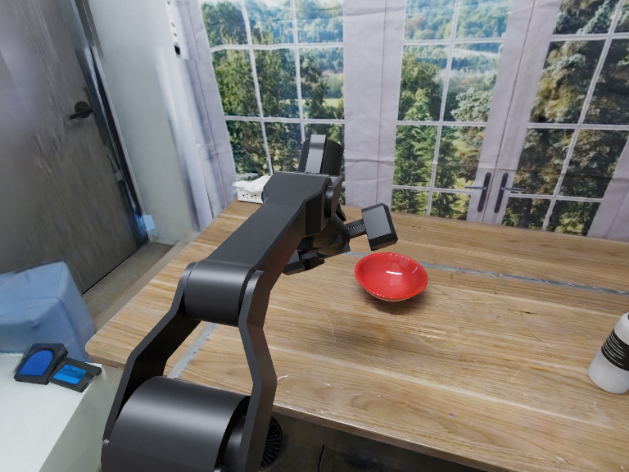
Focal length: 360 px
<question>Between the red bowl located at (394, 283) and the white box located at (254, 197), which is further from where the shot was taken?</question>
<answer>white box</answer>
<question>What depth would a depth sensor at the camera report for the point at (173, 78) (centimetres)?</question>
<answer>194.6</answer>
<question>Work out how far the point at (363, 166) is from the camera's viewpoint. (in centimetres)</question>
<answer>111.7</answer>
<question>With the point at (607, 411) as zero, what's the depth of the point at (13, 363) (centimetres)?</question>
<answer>74.2</answer>
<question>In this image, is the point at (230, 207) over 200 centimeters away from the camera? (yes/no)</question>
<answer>no</answer>
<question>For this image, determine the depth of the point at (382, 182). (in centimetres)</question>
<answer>113.2</answer>
